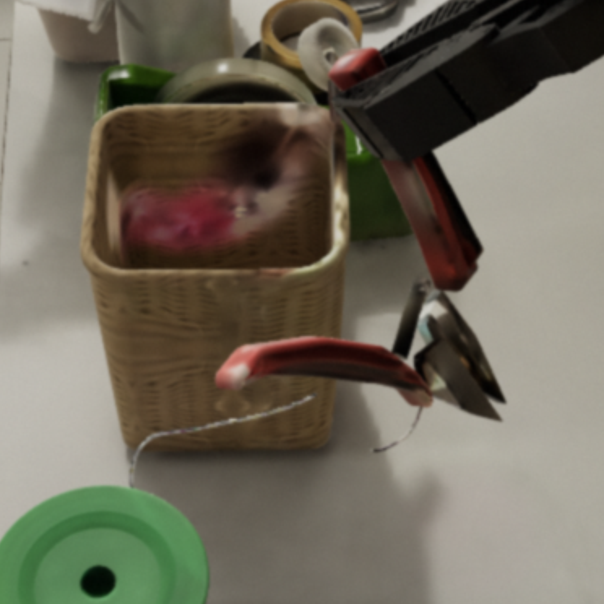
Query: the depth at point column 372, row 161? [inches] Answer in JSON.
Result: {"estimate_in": 31.7}
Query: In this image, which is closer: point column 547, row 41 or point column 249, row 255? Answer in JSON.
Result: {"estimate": "point column 547, row 41"}
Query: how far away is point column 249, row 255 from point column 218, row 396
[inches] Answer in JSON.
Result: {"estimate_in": 4.5}
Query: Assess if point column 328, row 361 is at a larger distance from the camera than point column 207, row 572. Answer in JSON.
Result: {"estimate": false}
